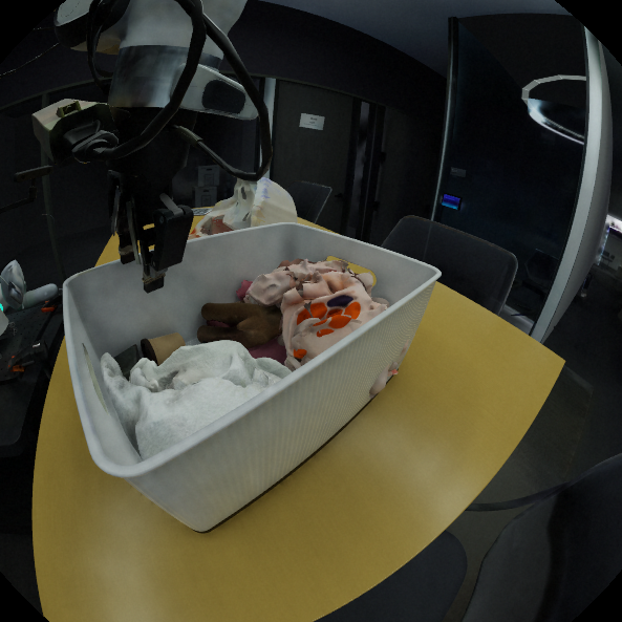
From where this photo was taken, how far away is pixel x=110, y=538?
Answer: roughly 14.1 cm
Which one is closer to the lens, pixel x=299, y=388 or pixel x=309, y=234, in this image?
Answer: pixel x=299, y=388
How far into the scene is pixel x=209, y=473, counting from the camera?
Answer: roughly 12.7 cm
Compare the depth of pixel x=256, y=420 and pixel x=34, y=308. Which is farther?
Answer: pixel x=34, y=308
